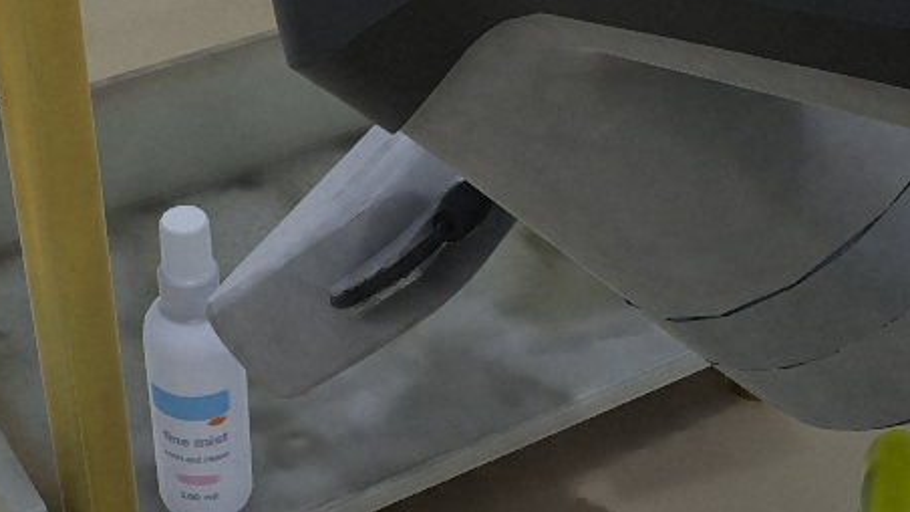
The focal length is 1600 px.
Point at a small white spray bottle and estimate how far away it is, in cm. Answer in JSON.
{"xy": [198, 436], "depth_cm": 59.5}
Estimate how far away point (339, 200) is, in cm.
41.0
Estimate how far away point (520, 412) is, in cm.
67.1
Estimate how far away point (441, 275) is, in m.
0.40
